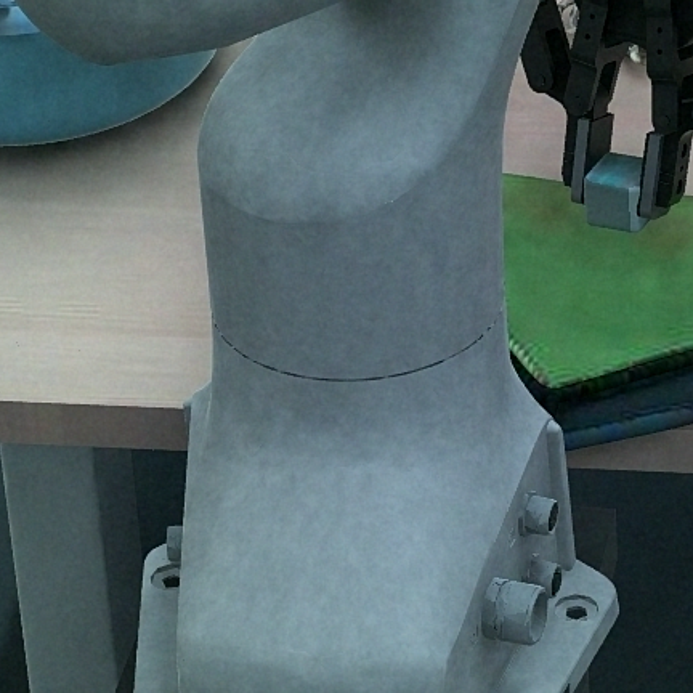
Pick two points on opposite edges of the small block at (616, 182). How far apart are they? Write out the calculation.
Actual size ≈ 3.3 cm
Opposite edges: (616, 152), (616, 229)
Size in pixels = 229 - 152 = 77 px
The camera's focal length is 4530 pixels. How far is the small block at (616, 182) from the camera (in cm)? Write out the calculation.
Distance from the camera = focal length * actual size / size in pixels = 4530 * 3.3 / 77 = 194.1 cm
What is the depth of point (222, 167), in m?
1.625
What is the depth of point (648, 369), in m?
1.892
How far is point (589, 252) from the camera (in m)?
1.964
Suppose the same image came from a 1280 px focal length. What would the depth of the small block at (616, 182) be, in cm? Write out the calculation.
Distance from the camera = focal length * actual size / size in pixels = 1280 * 3.3 / 77 = 54.9 cm
